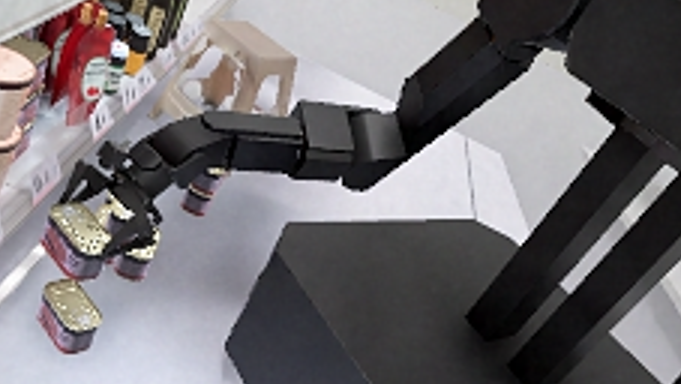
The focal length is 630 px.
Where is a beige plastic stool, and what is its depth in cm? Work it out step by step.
Location: (178, 94)
Edge pixels: (177, 70), (296, 65)
Apparent size = √((296 − 177)² + (70 − 65)²) = 119 px
Physical size ≈ 28.0 cm
Depth = focal length × physical size ÷ apparent size = 630 × 28.0 ÷ 119 = 148.2 cm
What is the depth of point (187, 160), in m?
0.858
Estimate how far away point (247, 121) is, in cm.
91.1
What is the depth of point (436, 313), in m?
0.942
